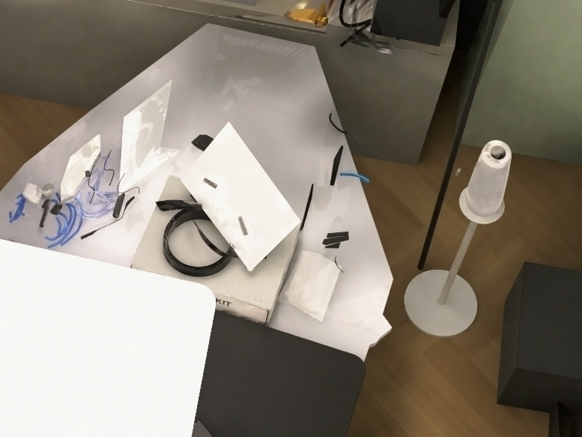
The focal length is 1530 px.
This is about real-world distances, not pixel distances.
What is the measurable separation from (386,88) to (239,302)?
1192 millimetres

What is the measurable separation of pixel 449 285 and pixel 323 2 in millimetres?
1053

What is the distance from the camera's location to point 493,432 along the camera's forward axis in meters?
5.177

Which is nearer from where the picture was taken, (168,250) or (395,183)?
(168,250)

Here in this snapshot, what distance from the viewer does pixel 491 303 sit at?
5418 millimetres

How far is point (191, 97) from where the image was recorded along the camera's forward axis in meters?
4.864

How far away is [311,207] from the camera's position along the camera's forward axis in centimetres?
471.0

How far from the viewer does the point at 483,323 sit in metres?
5.375

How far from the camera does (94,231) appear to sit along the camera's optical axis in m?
4.588

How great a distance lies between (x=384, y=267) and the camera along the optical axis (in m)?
4.633

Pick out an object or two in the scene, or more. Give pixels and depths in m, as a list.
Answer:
- black ring [184, 214]: 4.473 m
- white board [261, 210]: 4.395 m

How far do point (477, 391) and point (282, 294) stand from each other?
1029mm

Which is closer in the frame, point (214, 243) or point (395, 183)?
point (214, 243)

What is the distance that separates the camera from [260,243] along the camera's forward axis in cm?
440.5

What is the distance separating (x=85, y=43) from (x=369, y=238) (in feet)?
4.311

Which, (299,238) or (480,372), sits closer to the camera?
(299,238)

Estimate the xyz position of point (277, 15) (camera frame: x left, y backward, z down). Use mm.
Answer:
(44, -4993, -660)

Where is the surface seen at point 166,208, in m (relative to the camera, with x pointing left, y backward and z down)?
(0.364, -4.500, -0.031)
